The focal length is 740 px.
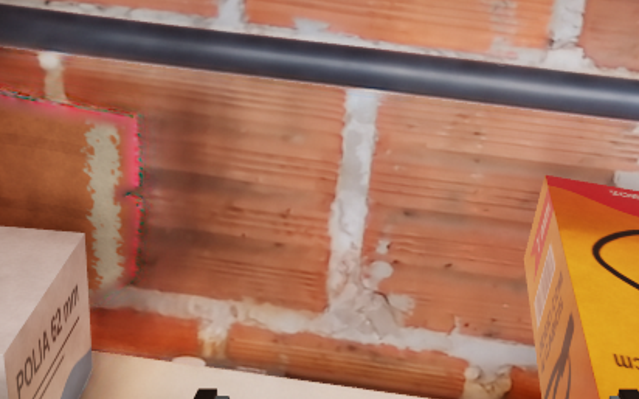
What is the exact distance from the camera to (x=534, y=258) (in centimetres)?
37.3

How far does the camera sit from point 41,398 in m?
0.41

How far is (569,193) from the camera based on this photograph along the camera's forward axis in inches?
14.40

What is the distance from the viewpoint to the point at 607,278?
288mm

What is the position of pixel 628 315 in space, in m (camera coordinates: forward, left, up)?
(0.264, -0.113, -0.042)

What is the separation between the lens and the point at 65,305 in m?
0.44

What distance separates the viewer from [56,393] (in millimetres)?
438

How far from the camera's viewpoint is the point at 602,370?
0.763ft

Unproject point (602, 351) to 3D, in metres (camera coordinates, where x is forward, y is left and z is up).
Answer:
(0.242, -0.094, -0.051)

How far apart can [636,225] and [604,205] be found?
0.02 meters

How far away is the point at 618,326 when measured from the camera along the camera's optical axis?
0.842ft

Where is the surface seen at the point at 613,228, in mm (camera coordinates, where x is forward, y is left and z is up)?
(332, -135, -14)

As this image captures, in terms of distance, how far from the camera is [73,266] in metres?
0.45
